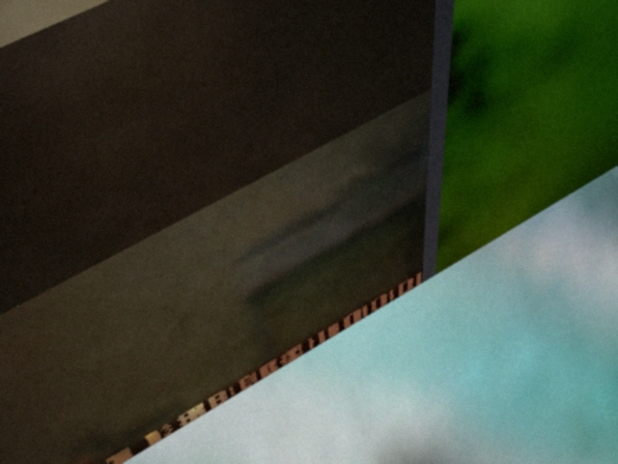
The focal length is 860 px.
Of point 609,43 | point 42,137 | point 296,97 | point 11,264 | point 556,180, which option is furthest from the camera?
point 556,180

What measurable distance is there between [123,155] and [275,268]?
1181 mm

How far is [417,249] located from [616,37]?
1455mm

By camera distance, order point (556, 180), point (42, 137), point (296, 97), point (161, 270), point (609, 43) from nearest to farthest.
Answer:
point (42, 137) → point (296, 97) → point (161, 270) → point (609, 43) → point (556, 180)

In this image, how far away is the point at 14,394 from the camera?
138.38 inches

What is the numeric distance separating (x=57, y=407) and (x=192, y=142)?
1413 millimetres

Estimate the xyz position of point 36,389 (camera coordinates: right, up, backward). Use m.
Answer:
(-1.128, -0.649, -3.567)

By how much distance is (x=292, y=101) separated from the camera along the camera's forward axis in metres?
3.270

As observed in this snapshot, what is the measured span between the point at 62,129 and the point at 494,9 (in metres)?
1.864

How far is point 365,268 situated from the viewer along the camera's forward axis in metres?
4.415

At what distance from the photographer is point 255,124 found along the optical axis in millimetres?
3239

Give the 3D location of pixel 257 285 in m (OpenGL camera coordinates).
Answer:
(-0.238, -0.246, -3.969)

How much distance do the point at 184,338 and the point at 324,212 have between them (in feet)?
2.819

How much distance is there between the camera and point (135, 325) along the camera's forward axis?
365.5 centimetres

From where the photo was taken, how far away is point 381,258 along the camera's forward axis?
444.3cm

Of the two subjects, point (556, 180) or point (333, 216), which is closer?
point (333, 216)

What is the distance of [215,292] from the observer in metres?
3.821

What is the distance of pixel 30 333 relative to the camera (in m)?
3.316

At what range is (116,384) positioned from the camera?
3866 millimetres

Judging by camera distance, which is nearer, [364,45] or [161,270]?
[364,45]

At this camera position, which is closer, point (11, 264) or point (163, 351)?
point (11, 264)

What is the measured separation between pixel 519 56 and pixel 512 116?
0.390 metres

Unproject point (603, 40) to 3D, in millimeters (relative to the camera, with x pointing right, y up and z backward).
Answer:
(1445, 939, -4228)
